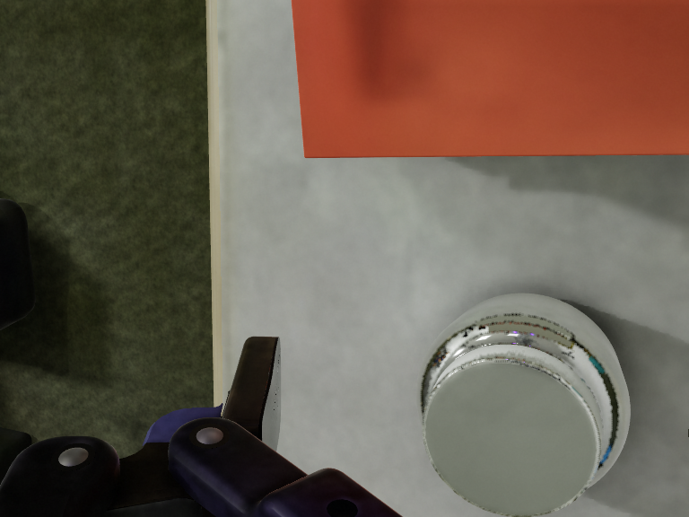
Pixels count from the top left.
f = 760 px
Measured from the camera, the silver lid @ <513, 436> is 0.27 m away.
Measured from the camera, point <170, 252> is 0.91 m away.
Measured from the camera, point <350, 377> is 0.35 m away.
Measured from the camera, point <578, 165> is 0.29 m away.
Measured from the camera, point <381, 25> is 0.22 m away.
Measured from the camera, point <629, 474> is 0.32 m away.
